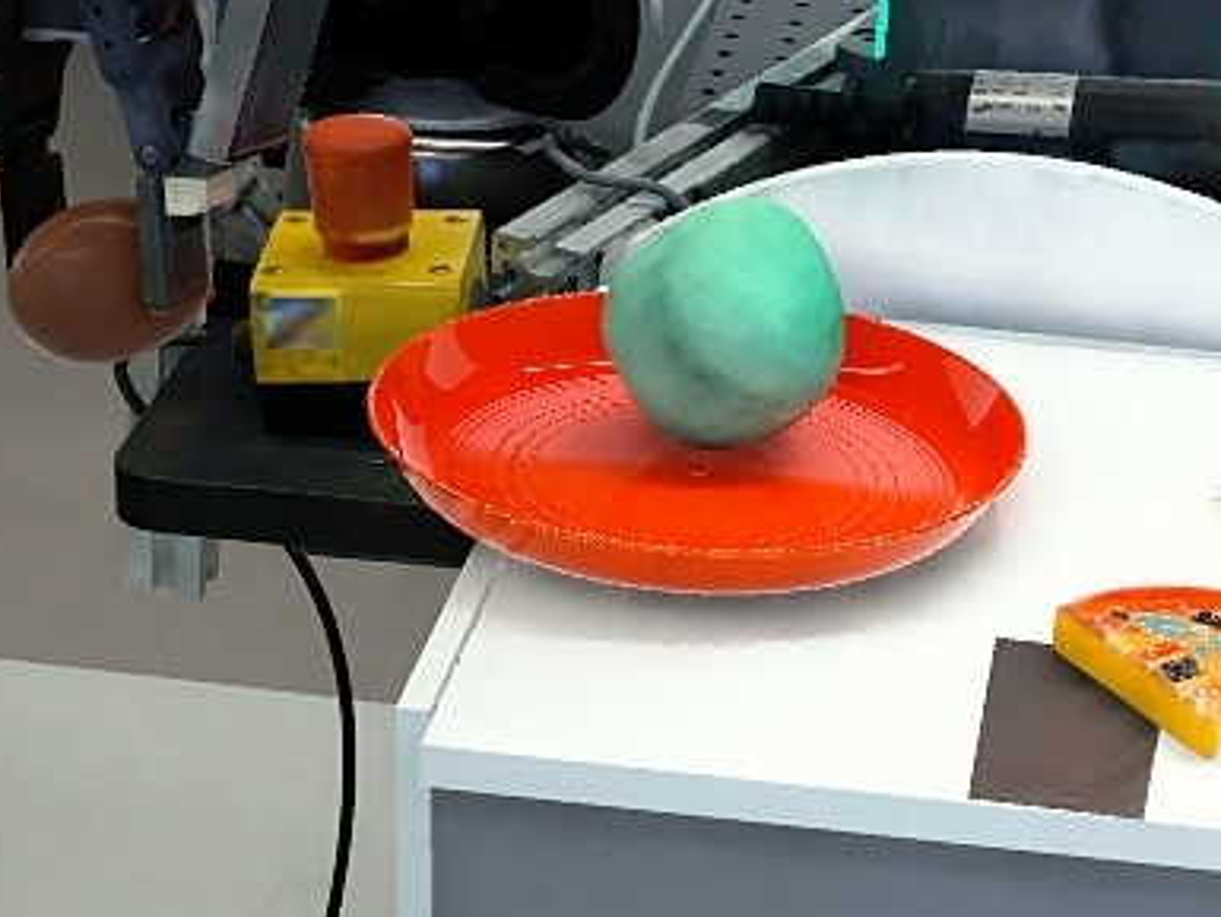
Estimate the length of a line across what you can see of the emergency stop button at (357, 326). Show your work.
Actual size ≈ 9.7 cm
Opposite edges: (318, 437), (412, 173)
Size in the image = √((412 − 318)² + (437 − 173)²) = 280 px
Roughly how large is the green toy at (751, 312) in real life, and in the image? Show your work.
Actual size ≈ 6.5 cm
Opposite edges: (628, 386), (830, 265)
Size in the image = √((830 − 628)² + (386 − 265)²) = 235 px
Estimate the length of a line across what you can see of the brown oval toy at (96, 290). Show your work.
Actual size ≈ 4.6 cm
Opposite edges: (44, 222), (145, 353)
Size in the image = √((145 − 44)² + (353 − 222)²) = 165 px
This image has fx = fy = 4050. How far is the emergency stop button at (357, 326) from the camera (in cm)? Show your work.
Distance from the camera = focal length × actual size ÷ size in the image = 4050 × 9.7 ÷ 280 = 140.3 cm
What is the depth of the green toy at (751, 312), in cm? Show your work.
Distance from the camera = focal length × actual size ÷ size in the image = 4050 × 6.5 ÷ 235 = 112.0 cm
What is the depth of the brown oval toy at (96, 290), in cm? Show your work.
Distance from the camera = focal length × actual size ÷ size in the image = 4050 × 4.6 ÷ 165 = 112.9 cm
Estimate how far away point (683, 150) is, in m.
1.529
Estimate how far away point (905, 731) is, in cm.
101.0
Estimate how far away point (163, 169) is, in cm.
105.1
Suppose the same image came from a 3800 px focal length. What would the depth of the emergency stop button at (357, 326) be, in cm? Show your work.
Distance from the camera = focal length × actual size ÷ size in the image = 3800 × 9.7 ÷ 280 = 131.6 cm
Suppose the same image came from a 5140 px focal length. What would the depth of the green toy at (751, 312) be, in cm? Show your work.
Distance from the camera = focal length × actual size ÷ size in the image = 5140 × 6.5 ÷ 235 = 142.2 cm
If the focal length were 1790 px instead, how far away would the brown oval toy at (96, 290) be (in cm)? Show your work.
Distance from the camera = focal length × actual size ÷ size in the image = 1790 × 4.6 ÷ 165 = 49.9 cm
